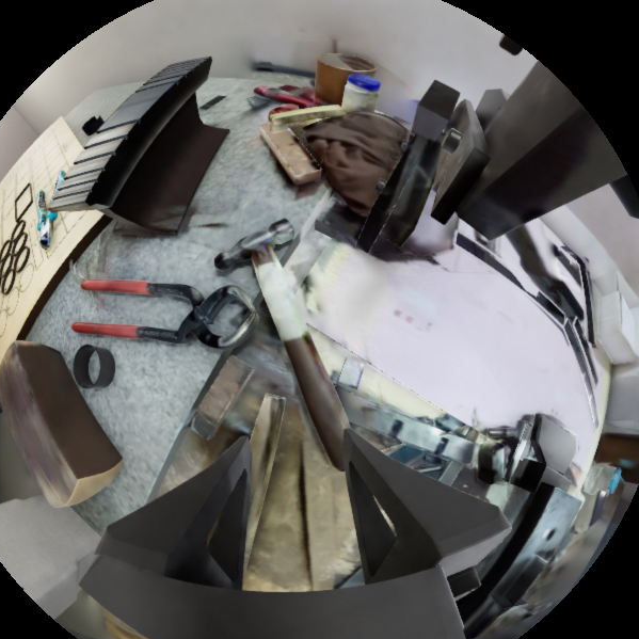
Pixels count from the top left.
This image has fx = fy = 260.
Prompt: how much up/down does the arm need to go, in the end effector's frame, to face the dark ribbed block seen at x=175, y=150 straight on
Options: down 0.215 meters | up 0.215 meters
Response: up 0.215 meters

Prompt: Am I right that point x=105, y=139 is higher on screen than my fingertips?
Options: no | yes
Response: yes

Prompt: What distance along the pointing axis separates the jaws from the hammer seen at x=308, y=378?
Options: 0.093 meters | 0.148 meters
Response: 0.093 meters

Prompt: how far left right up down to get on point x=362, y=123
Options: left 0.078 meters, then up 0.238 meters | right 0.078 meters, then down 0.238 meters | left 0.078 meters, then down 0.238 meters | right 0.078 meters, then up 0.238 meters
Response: right 0.078 meters, then up 0.238 meters

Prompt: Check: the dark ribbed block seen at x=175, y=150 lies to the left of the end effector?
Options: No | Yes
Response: Yes

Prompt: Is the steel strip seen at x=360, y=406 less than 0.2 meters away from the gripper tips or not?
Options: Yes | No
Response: Yes

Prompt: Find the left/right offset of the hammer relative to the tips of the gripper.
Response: right 0.012 meters

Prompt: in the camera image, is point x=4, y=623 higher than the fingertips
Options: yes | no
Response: no

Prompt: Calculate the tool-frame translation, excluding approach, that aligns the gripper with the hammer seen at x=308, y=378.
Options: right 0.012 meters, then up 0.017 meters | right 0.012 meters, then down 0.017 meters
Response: right 0.012 meters, then down 0.017 meters

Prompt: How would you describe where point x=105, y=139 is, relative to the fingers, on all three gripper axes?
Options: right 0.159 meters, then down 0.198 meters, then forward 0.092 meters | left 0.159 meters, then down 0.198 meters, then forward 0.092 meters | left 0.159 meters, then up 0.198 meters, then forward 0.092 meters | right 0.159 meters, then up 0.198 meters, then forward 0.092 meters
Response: left 0.159 meters, then up 0.198 meters, then forward 0.092 meters

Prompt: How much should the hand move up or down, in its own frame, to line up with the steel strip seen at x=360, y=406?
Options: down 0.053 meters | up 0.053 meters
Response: down 0.053 meters

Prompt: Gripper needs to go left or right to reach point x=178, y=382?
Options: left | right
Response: left

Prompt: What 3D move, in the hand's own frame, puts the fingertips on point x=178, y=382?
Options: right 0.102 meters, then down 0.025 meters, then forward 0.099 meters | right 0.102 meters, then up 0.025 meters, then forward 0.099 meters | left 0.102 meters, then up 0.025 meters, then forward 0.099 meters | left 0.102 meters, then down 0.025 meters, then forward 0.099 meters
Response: left 0.102 meters, then down 0.025 meters, then forward 0.099 meters

